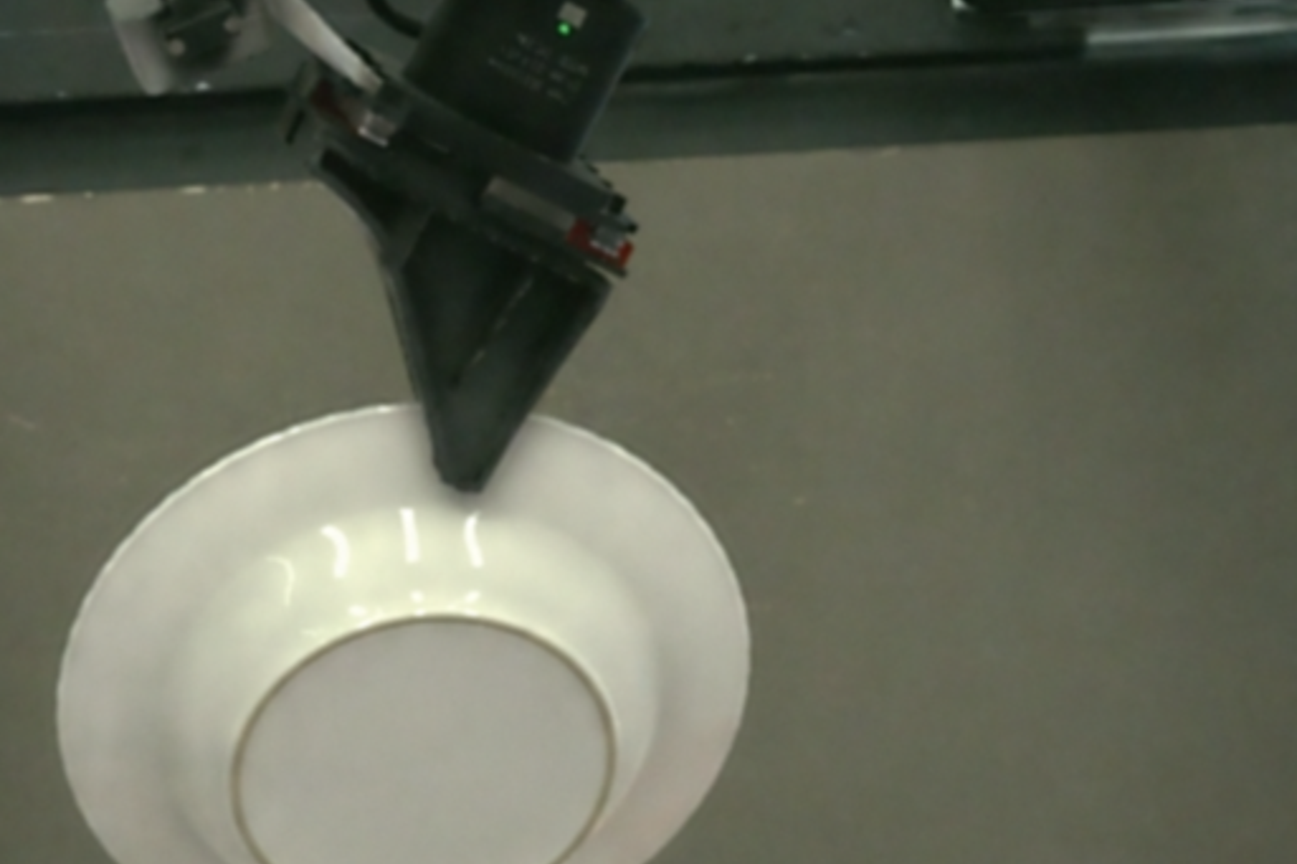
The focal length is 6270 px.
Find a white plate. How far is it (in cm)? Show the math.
Position in the image: (386, 622)
Edges: (58, 682), (747, 682)
Span in the image = 747 - 58 = 689 px
Actual span ≈ 21.1 cm
Distance = focal length · actual span / span in the image = 6270 · 21.1 / 689 = 192.0 cm
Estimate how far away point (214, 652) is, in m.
1.861
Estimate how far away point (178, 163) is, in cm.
232.0
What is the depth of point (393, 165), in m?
1.798
